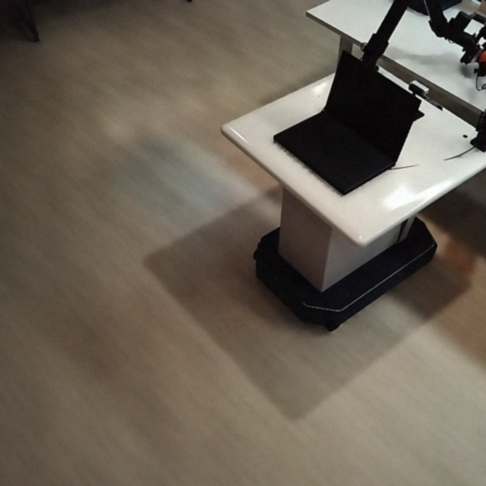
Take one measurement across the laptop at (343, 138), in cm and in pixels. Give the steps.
Real span ≈ 41.2 cm
Opposite edges: (315, 173), (390, 80)
Span in the image = √((390 - 315)² + (173 - 80)²) = 119 px
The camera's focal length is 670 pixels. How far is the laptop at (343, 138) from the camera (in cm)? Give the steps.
Distance = focal length · real span / span in the image = 670 · 41.2 / 119 = 232.0 cm
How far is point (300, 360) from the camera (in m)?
2.71
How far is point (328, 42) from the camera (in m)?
4.35
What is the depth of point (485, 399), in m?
2.62
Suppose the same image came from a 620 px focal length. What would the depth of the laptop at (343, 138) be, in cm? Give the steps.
Distance = focal length · real span / span in the image = 620 · 41.2 / 119 = 214.7 cm
